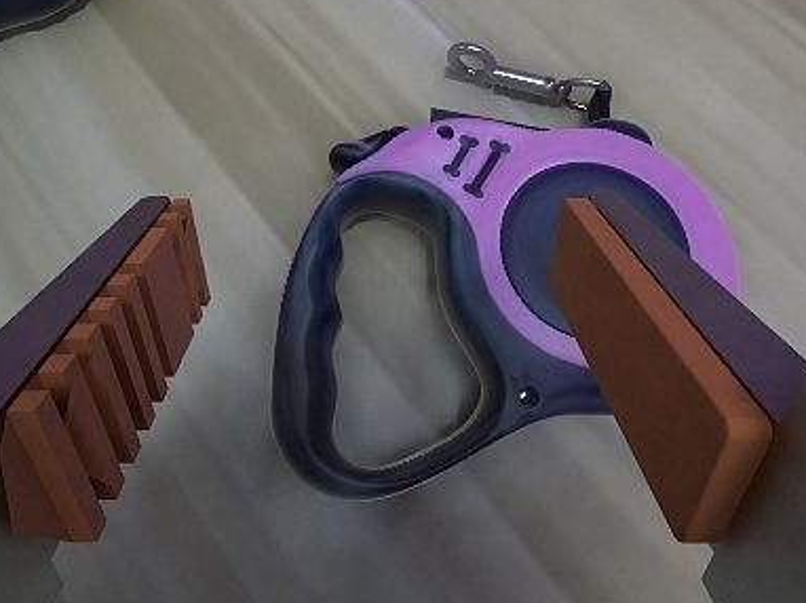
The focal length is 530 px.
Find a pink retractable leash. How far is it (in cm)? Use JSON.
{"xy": [526, 359], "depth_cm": 12.8}
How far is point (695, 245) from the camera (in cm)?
13.5
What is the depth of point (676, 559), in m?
0.139
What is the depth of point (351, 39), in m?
0.192
